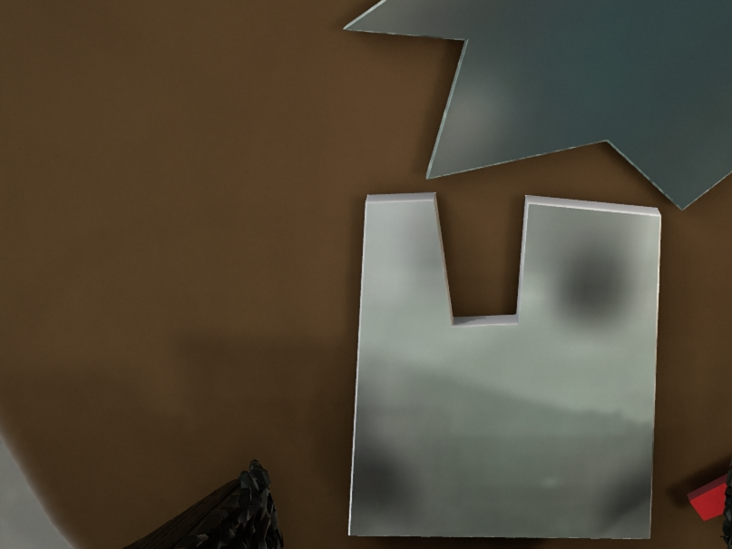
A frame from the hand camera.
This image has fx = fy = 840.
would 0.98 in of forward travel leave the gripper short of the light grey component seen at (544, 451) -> no
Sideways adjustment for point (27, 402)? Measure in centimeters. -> left: 8.3 cm
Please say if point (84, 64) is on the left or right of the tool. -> left
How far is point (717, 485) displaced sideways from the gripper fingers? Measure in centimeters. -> right: 3.9 cm
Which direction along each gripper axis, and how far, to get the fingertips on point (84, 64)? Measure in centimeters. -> left: 6.2 cm, then up: 6.7 cm, then forward: 1.4 cm
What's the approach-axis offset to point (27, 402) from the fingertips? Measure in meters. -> 0.016 m
